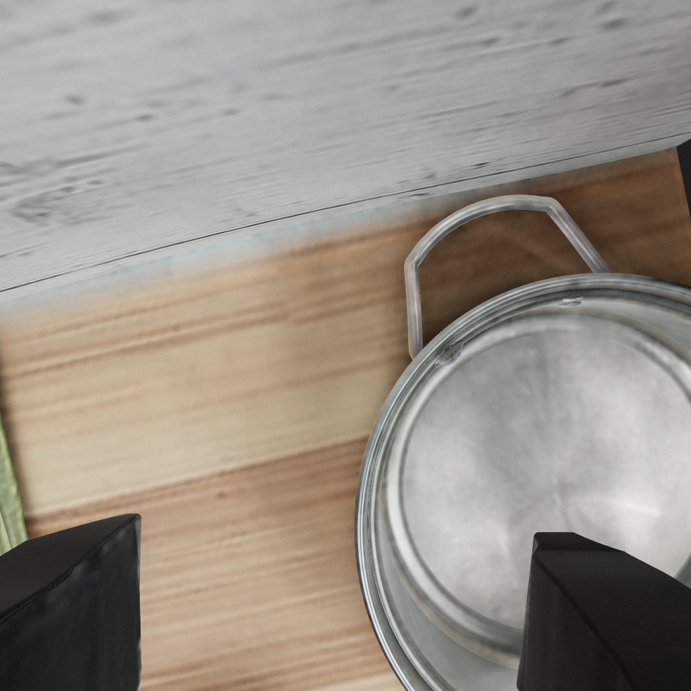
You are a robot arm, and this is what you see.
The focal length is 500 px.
Of the surface at <616, 289> and the surface at <119, 499>, which has the smaller depth?
The surface at <616, 289>.
Could you estimate how far the surface at <388, 250> is from the camera?
4.7 in.
Looking at this photo, what's the depth of the surface at <443, 651>?
4.3 in.
From the camera's point of view, is the surface at <465, 627> more than 8 in away?
Nope.
From the camera, how far is the surface at <270, 418>?
4.9 in.
Give the depth of the surface at <296, 625> relative to the camera.
5.0 in.
How far apart are the surface at <388, 250> and the surface at <296, 625> in real space, point to point?
3.8 in.
